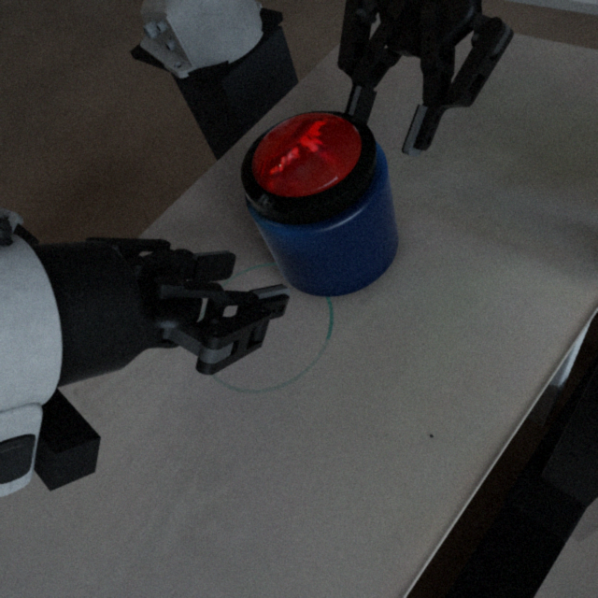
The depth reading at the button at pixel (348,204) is 35.1 centimetres.
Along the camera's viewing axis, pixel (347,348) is 39.5 centimetres out.
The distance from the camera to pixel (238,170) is 53.5 centimetres.
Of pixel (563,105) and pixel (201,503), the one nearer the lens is pixel (201,503).
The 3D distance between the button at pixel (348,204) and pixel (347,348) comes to 11.1 centimetres.
